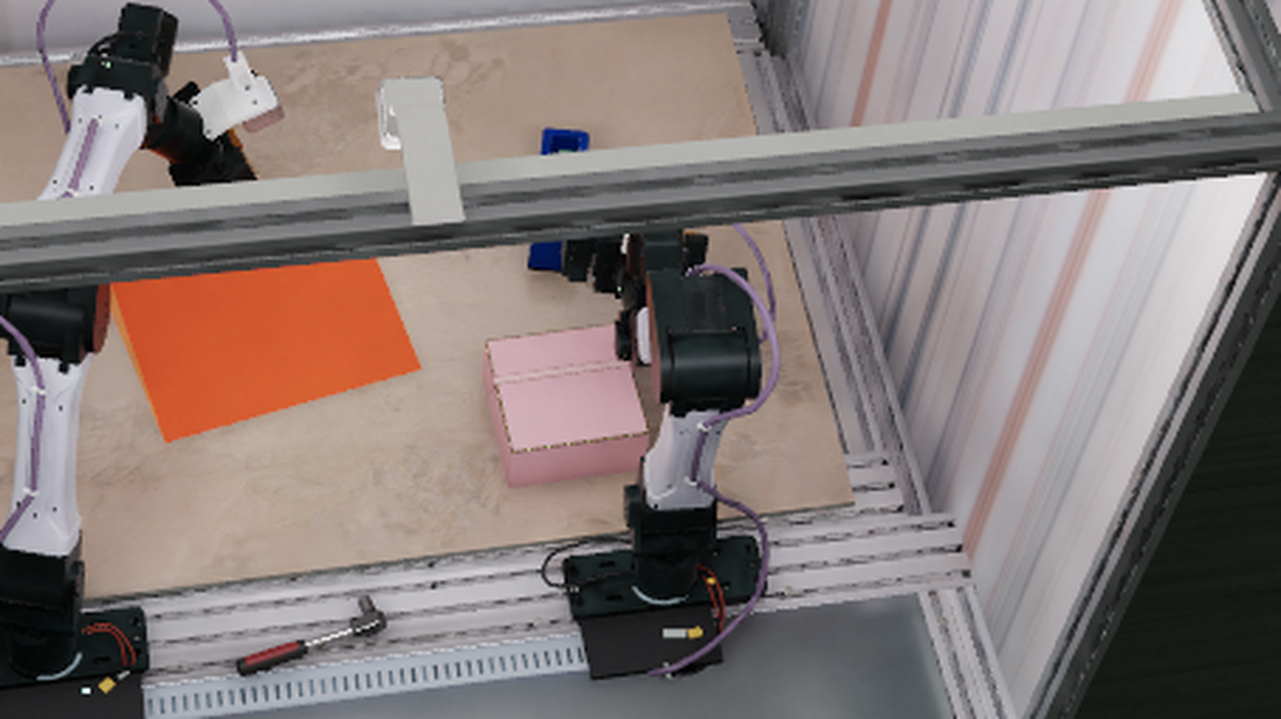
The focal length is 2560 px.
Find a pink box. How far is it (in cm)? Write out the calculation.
Pixel: (571, 401)
Edges: (554, 330), (576, 478)
Size in pixels = sqrt((576 - 554)**2 + (478 - 330)**2) = 150 px
Real size ~ 15.8 cm
Depth = focal length * real size / size in pixels = 2560 * 15.8 / 150 = 269.7 cm
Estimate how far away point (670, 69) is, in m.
2.98
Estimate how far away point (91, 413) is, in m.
2.64
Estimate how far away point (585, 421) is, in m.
2.60
